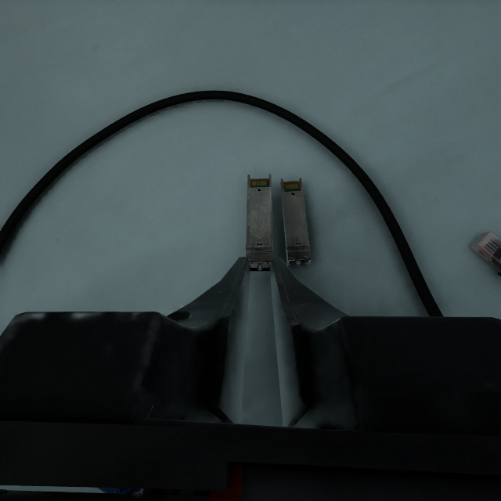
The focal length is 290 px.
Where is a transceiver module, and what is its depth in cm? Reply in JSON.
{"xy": [261, 237], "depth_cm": 14.8}
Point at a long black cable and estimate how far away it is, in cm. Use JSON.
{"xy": [104, 133], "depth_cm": 20.8}
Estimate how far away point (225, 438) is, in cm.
2.7
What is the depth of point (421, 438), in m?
0.026
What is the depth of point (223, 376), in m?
0.068
